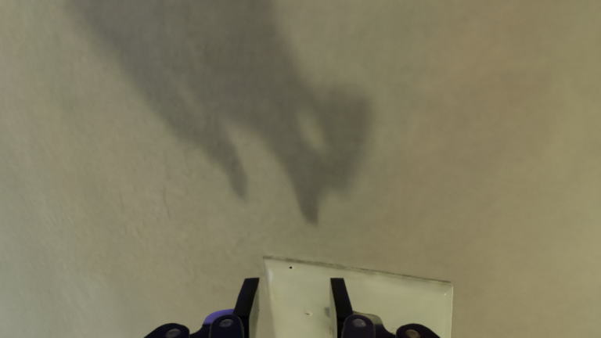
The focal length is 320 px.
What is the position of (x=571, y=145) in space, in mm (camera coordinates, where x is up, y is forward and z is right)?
(11, 144, 124)

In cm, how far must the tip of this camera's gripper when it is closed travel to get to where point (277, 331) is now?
9.8

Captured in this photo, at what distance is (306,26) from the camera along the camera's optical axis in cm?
17.3

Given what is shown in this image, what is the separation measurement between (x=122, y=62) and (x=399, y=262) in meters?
0.236

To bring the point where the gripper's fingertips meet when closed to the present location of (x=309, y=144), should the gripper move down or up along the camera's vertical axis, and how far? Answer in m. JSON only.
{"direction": "up", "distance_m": 0.082}

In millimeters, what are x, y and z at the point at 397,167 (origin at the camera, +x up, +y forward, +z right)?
(1, 177, 55)

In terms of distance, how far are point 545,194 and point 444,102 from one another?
0.216ft

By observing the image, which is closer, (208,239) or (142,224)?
(208,239)

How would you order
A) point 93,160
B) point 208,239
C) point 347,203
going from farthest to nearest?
point 93,160
point 208,239
point 347,203

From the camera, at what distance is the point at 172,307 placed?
0.968 feet

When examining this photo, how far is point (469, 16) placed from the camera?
14.4cm

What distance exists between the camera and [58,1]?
23.6 cm

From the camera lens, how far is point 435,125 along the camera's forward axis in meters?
0.163

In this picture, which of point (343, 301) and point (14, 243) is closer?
point (343, 301)

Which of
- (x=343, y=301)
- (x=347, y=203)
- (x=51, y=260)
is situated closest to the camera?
(x=343, y=301)

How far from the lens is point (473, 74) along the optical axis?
15.0 centimetres

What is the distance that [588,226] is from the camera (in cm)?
15.1

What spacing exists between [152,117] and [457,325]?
249 millimetres

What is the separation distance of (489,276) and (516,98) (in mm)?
97

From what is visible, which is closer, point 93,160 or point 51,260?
point 93,160

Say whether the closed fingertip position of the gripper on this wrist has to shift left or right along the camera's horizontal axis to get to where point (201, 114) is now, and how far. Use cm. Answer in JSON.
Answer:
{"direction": "left", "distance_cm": 6.5}

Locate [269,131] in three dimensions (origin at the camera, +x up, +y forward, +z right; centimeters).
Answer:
(2.4, 20.1, -2.0)

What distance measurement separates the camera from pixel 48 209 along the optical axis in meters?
0.326

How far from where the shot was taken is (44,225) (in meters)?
0.339

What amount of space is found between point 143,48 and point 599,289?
30.1cm

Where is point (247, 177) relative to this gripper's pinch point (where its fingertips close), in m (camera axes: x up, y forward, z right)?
(0.061, 0.052, -0.034)

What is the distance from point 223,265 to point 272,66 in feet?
0.523
